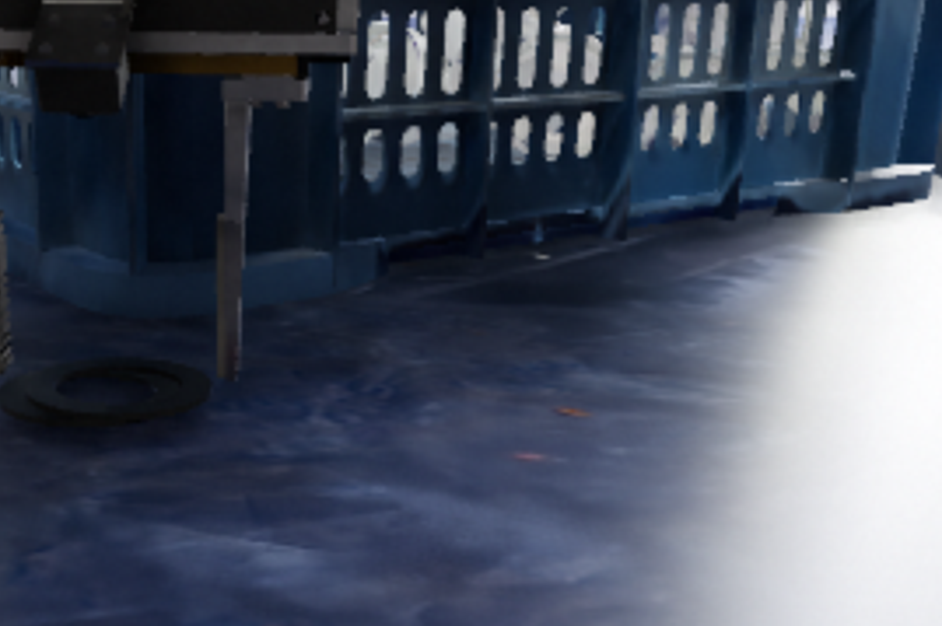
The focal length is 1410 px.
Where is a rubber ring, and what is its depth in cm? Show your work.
Pixel: (197, 393)
Opposite edges: (24, 388), (212, 388)
Size in the image = 212 − 24 = 188 px
Physical size ≈ 6.4 cm
Distance from the camera = focal length × physical size ÷ size in the image = 1410 × 6.4 ÷ 188 = 48.0 cm
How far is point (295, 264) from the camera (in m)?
0.617
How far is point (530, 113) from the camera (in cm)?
69.1
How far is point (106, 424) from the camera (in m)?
0.460
